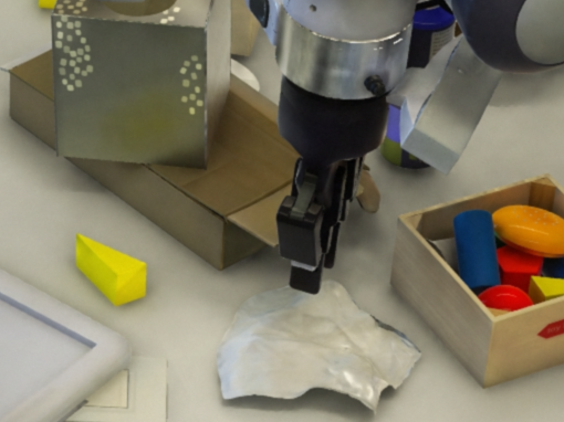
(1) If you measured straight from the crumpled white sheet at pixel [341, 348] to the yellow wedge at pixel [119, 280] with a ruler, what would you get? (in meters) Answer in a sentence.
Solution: The estimated distance from the yellow wedge at pixel [119, 280] to the crumpled white sheet at pixel [341, 348] is 0.16 m.
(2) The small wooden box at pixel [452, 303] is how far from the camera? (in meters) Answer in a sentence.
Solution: In this image, the depth of the small wooden box at pixel [452, 303] is roughly 2.01 m.
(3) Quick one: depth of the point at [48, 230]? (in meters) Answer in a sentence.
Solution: Relative to the camera, the point at [48, 230] sits at a depth of 2.11 m.
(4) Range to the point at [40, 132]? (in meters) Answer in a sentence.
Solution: The point at [40, 132] lies at roughly 2.19 m from the camera.
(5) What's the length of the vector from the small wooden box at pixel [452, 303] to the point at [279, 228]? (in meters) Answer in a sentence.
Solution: The distance of the small wooden box at pixel [452, 303] from the point at [279, 228] is about 0.16 m.
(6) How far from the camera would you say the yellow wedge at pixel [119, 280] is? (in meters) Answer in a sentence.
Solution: The depth of the yellow wedge at pixel [119, 280] is 2.03 m.
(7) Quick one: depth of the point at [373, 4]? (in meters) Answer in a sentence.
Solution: The distance from the camera to the point at [373, 4] is 1.83 m.
